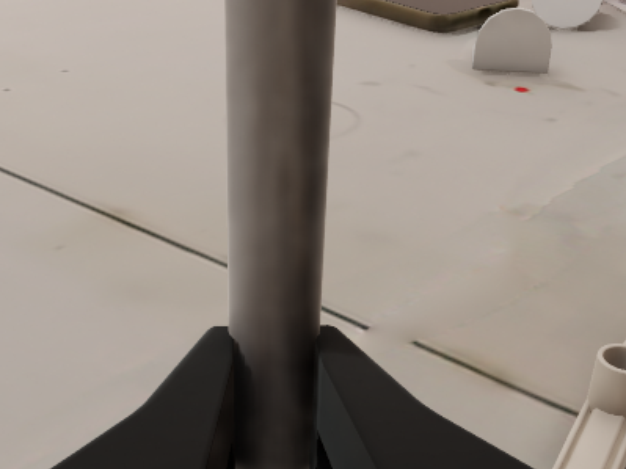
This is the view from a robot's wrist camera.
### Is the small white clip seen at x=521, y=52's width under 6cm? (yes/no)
yes

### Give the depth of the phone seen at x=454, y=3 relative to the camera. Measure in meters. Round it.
0.62m, roughly.

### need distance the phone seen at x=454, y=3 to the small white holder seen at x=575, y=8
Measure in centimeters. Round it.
Straight line: 7cm.

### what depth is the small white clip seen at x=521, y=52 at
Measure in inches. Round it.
Roughly 21in.

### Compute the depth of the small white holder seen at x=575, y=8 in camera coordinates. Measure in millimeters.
Looks like 604mm.

